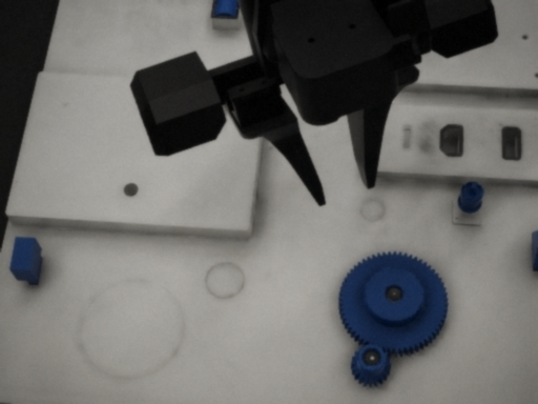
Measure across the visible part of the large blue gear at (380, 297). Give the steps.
Actual span ≈ 6.3 cm
Edge pixels: (341, 283), (444, 322)
Span in pixels = √((444 - 341)² + (322 - 283)²) = 110 px
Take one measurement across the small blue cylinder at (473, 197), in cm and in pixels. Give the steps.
Actual span ≈ 1.4 cm
Edge pixels: (460, 193), (482, 201)
Span in pixels = √((482 - 460)² + (201 - 193)²) = 23 px
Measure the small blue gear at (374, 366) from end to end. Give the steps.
Actual span ≈ 2.2 cm
Edge pixels: (350, 366), (390, 366)
Span in pixels = 390 - 350 = 40 px
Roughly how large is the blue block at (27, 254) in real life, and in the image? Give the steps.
Actual span ≈ 2.6 cm
Edge pixels: (23, 280), (30, 238)
Span in pixels = √((30 - 23)² + (280 - 238)²) = 43 px
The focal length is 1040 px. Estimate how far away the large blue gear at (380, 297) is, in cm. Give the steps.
Depth = focal length · actual span / span in pixels = 1040 · 6.3 / 110 = 59.6 cm
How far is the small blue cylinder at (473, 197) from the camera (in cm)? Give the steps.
Depth = focal length · actual span / span in pixels = 1040 · 1.4 / 23 = 63.3 cm
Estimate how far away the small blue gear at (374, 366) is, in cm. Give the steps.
Depth = focal length · actual span / span in pixels = 1040 · 2.2 / 40 = 57.2 cm
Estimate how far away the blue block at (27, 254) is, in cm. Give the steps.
Depth = focal length · actual span / span in pixels = 1040 · 2.6 / 43 = 62.9 cm
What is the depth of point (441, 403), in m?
0.58
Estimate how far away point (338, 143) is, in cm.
66.2
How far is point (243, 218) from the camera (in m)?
0.63
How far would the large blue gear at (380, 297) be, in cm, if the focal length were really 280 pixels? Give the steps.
Depth = focal length · actual span / span in pixels = 280 · 6.3 / 110 = 16.0 cm
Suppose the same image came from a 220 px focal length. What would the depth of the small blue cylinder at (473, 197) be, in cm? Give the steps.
Depth = focal length · actual span / span in pixels = 220 · 1.4 / 23 = 13.4 cm
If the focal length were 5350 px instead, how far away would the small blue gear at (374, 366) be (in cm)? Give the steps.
Depth = focal length · actual span / span in pixels = 5350 · 2.2 / 40 = 294.3 cm
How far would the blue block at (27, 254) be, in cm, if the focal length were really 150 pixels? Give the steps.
Depth = focal length · actual span / span in pixels = 150 · 2.6 / 43 = 9.1 cm
